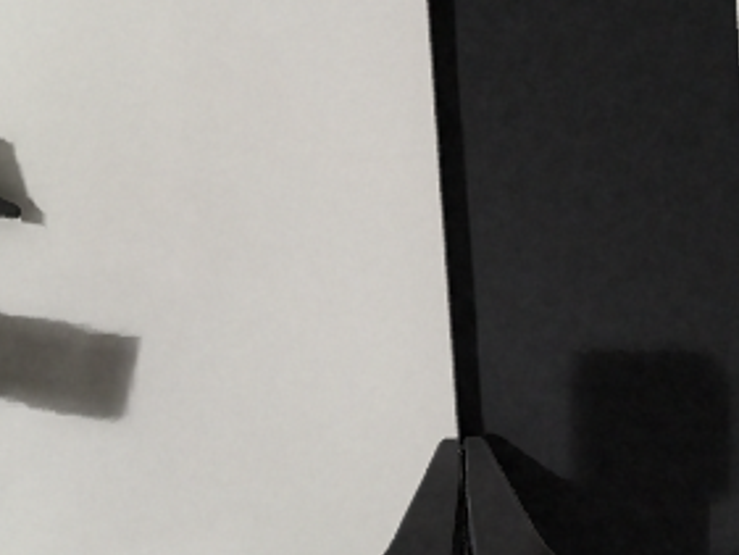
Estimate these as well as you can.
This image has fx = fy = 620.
How far is the surface at (487, 290) from me, looking through this camera in metres? Tell me briefly.
=> Relative to the camera, the surface at (487, 290) sits at a depth of 0.115 m.
Is the distance from the camera to the surface at (577, 232) smaller than the distance from the camera to the surface at (122, 540)?
=> Yes.
The surface at (700, 111) is how far from the camera in metres? Tell me briefly.
=> The surface at (700, 111) sits 0.122 m from the camera.
Is the surface at (556, 67) at a shallower depth than the surface at (177, 548)?
=> Yes.
Tell me the distance between the surface at (177, 548) and the surface at (487, 290). Answer in metres. Tell me briefly.
=> The straight-line distance between the surface at (177, 548) and the surface at (487, 290) is 0.138 m.
